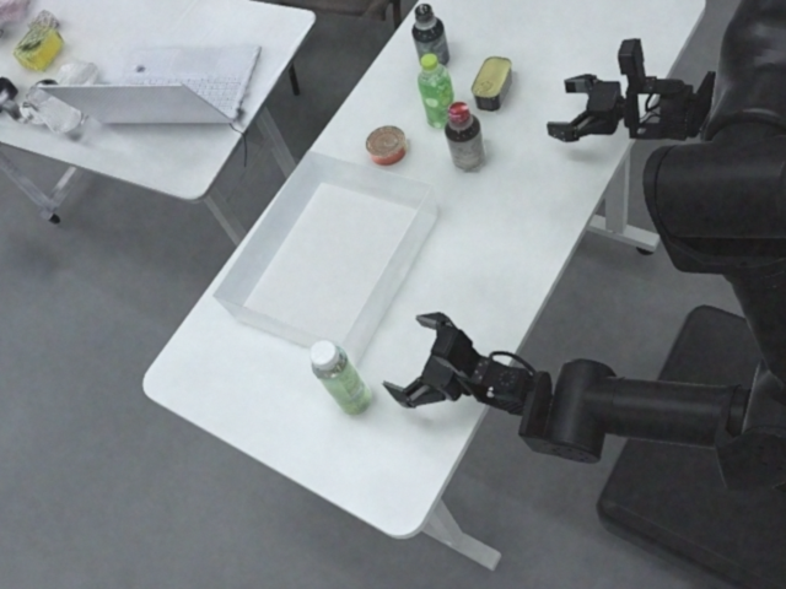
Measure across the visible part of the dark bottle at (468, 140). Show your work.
Real size ~ 6.5 cm
Edges: (448, 146), (483, 137)
Size in pixels = sqrt((483 - 448)**2 + (146 - 137)**2) = 36 px
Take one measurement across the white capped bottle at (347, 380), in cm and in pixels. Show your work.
Real size ~ 5.5 cm
Edges: (329, 394), (358, 373)
Size in pixels = sqrt((358 - 329)**2 + (394 - 373)**2) = 36 px
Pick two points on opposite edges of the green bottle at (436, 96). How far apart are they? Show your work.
Real size ~ 6.2 cm
Edges: (421, 100), (454, 93)
Size in pixels = sqrt((454 - 421)**2 + (100 - 93)**2) = 34 px
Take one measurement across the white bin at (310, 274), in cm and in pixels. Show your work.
Real size ~ 34.7 cm
Edges: (281, 337), (373, 168)
Size in pixels = sqrt((373 - 281)**2 + (337 - 168)**2) = 192 px
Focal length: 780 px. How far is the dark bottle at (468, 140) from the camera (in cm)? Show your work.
Depth = focal length * real size / size in pixels = 780 * 6.5 / 36 = 140.8 cm
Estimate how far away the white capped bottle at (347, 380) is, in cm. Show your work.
Depth = focal length * real size / size in pixels = 780 * 5.5 / 36 = 119.2 cm
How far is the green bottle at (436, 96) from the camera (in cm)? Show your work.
Depth = focal length * real size / size in pixels = 780 * 6.2 / 34 = 142.2 cm
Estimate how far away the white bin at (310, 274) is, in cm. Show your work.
Depth = focal length * real size / size in pixels = 780 * 34.7 / 192 = 141.0 cm
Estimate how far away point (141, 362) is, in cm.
236.0
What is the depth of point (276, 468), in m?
1.24
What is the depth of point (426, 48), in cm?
154.1
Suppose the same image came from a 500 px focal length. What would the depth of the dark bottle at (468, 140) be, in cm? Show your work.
Depth = focal length * real size / size in pixels = 500 * 6.5 / 36 = 90.3 cm
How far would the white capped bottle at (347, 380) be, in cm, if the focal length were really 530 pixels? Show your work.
Depth = focal length * real size / size in pixels = 530 * 5.5 / 36 = 81.0 cm
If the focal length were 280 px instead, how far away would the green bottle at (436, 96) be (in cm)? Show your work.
Depth = focal length * real size / size in pixels = 280 * 6.2 / 34 = 51.1 cm
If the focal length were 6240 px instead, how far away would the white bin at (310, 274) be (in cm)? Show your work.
Depth = focal length * real size / size in pixels = 6240 * 34.7 / 192 = 1127.8 cm
